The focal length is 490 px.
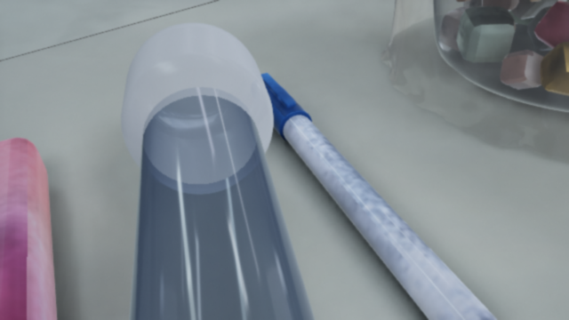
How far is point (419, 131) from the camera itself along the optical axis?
6.99 inches

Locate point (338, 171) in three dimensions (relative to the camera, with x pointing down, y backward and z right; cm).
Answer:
(0.3, -14.2, 1.6)

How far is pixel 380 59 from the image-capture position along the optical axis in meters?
0.237

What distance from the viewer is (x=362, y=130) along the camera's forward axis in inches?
7.17

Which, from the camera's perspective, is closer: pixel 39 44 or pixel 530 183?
pixel 530 183

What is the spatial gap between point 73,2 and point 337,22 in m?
0.236

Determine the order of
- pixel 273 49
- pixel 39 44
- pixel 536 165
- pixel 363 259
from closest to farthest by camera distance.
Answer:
pixel 363 259
pixel 536 165
pixel 273 49
pixel 39 44

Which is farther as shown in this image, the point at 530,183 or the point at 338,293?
the point at 530,183

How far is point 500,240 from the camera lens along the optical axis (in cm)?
12.8

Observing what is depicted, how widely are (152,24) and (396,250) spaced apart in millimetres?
262

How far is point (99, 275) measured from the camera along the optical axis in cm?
13.2

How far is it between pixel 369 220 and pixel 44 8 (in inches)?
14.47

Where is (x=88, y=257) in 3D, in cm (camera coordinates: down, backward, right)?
(2.7, -13.8, -5.5)

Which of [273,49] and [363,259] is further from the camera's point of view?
[273,49]

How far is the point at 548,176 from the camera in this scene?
5.83 inches

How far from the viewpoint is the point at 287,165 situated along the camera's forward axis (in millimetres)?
167

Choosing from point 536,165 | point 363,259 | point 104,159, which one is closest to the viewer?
point 363,259

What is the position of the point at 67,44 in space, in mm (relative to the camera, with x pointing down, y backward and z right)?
(-72, -305, -135)

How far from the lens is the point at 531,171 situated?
5.95 inches

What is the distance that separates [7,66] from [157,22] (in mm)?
95

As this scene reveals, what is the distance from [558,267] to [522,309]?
0.058 ft

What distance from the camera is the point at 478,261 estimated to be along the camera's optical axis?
0.122 m
